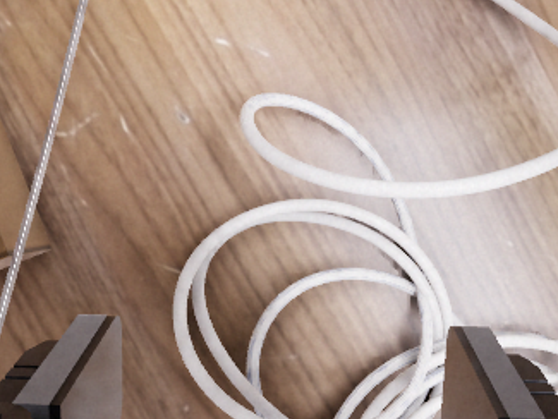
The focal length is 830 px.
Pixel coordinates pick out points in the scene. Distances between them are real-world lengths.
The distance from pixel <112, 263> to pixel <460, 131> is 15.6 centimeters.
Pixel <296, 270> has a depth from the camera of 34.8 centimeters.
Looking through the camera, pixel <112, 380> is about 14.6 centimeters away.
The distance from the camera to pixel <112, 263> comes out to 34.7 centimeters.
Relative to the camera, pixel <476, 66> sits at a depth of 34.9 centimeters.
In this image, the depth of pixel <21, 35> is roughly 34.7 centimeters.
